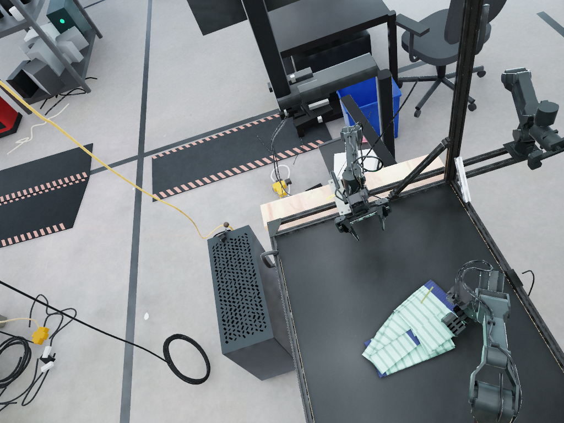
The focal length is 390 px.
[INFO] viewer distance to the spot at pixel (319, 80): 185 cm
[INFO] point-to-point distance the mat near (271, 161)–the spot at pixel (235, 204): 44 cm
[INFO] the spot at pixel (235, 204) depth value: 283 cm
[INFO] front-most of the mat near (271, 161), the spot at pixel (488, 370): The spot at pixel (488, 370)
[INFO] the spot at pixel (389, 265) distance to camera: 137 cm
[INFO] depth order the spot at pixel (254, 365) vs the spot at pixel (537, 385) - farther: The spot at pixel (254, 365)
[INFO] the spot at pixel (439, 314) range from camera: 122 cm
